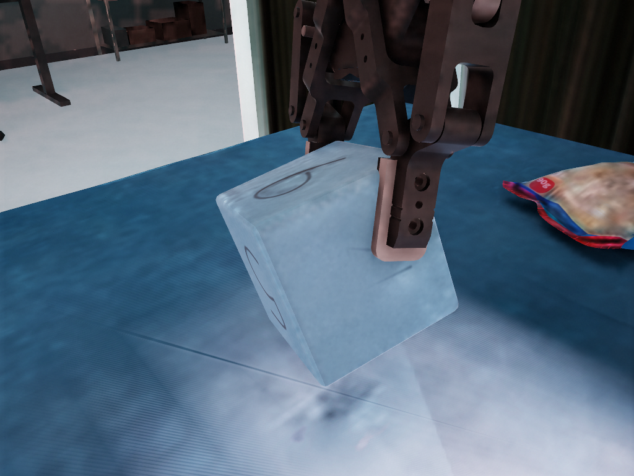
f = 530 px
(1) Depth comparison between the spot at pixel (519, 265) and the light blue numbered cube near (369, 298): which is farther? Reply in plain English.
Solution: The spot at pixel (519, 265) is the farther one.
(2) From the camera, how far is the snack bag near (568, 203)? Reply in plain English.
Solution: Close to 39.5 centimeters.
(3) Which sits further from the lens, the spot at pixel (84, 354) or the spot at pixel (433, 302)? Reply in plain English.
Solution: The spot at pixel (84, 354) is further.
(4) Say how far the spot at pixel (51, 403) is from the spot at pixel (519, 265). Reply in plain English.
Solution: That's roughly 29.3 centimeters.
(5) Compare the depth of the spot at pixel (51, 403) and the spot at pixel (577, 147); which is closer to the camera? Reply in plain English.
Solution: It's the spot at pixel (51, 403).
(6) How far into the scene is the spot at pixel (556, 396), counting from the camera? Reply in plain English.
Solution: Its depth is about 25.8 centimeters.
(7) Tell me the distance from the viewpoint to the spot at pixel (279, 142). Reply in plain English.
Solution: About 59.2 centimeters.
